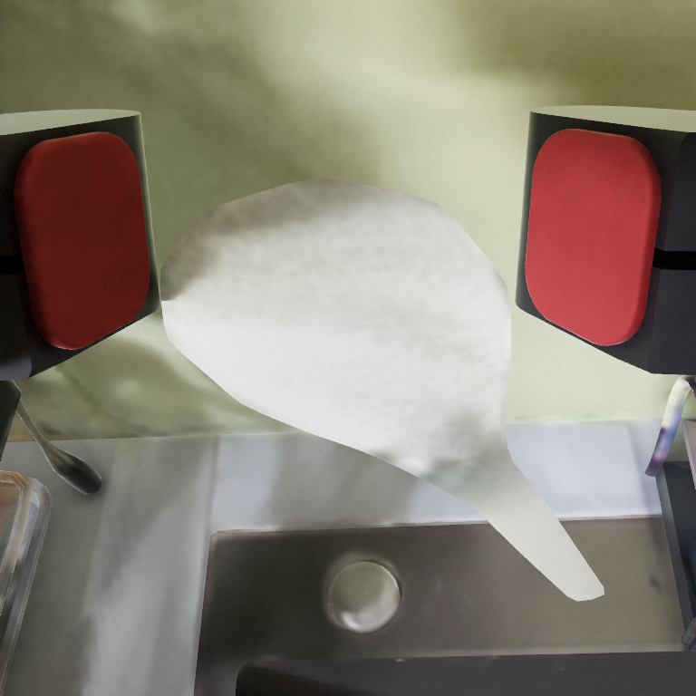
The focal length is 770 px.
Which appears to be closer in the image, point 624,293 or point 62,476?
point 624,293

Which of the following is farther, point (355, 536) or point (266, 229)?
point (355, 536)

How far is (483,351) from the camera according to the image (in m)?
0.17

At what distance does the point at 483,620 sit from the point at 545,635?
0.03 m

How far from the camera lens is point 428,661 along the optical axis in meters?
0.41

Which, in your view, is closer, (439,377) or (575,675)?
(439,377)

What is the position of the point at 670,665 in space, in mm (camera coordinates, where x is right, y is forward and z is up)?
(171, 409, -169)

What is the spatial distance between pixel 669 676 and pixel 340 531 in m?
0.20

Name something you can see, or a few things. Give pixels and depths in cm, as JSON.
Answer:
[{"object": "white rice paddle", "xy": [398, 308], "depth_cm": 16.1}, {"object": "round metal cap", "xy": [356, 607], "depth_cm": 41.7}]

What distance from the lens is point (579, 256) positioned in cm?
13.1

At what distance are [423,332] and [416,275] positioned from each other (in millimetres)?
17

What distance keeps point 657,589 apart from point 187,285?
35.1cm

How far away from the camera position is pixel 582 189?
0.13m

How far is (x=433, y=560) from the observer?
43.2cm

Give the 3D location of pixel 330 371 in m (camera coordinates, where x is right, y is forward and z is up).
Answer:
(-0.004, 0.174, -0.005)

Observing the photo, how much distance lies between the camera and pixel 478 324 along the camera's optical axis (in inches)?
6.42

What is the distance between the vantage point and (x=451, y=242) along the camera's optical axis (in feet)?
0.48

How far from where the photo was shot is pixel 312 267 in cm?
15.2
